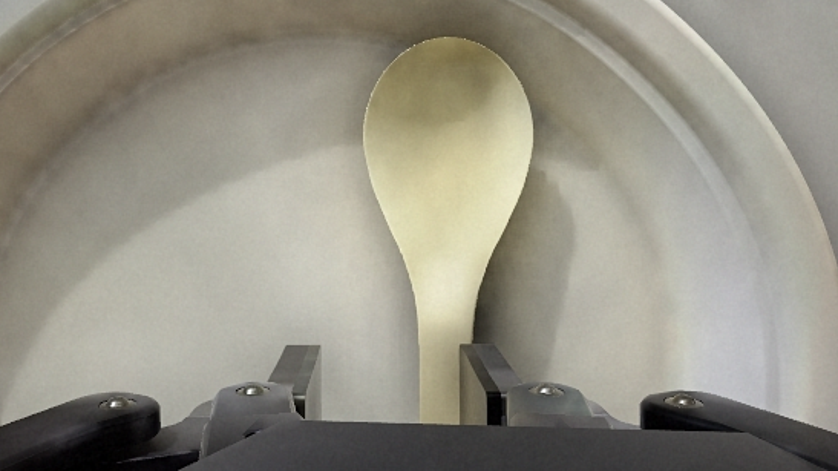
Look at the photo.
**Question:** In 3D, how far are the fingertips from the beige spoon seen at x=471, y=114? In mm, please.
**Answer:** 63 millimetres

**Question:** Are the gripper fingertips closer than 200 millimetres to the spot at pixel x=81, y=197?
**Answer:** yes

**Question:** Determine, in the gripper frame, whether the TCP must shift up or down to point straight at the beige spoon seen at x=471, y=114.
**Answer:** up

